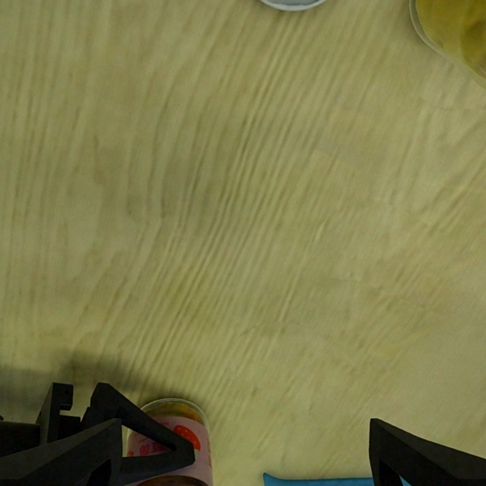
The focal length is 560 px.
Across and up/down, how far is the spot at (387, 118) from where the TCP is pointing?
right 8.2 cm, up 10.3 cm
Please estimate how far the spot at (387, 118) lies ahead of the gripper tips along its pointing axis.
approximately 16.5 cm
